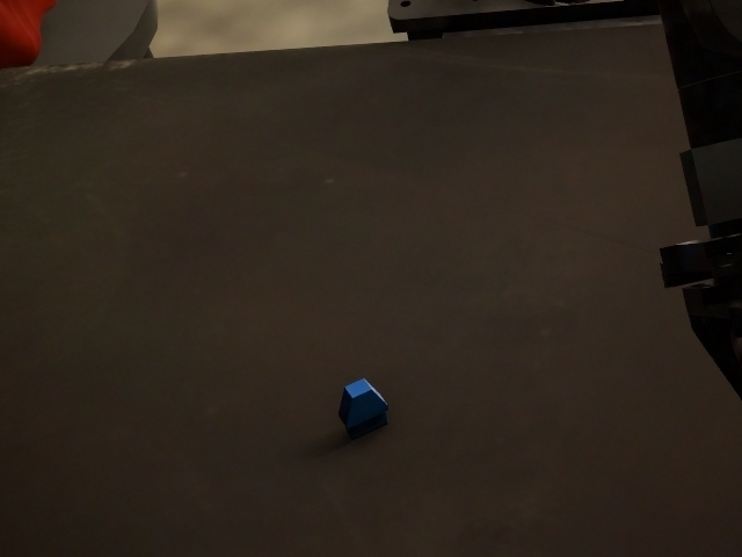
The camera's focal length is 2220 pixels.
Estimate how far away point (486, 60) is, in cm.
121.4
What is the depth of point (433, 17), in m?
1.233
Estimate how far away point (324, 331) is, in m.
1.069
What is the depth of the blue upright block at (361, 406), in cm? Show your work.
Actual size ≈ 2.1 cm
Opposite edges: (339, 417), (382, 398)
Size in the image = √((382 − 339)² + (417 − 398)²) = 47 px
Distance from the camera = focal length × actual size / size in the image = 2220 × 2.1 / 47 = 99.2 cm
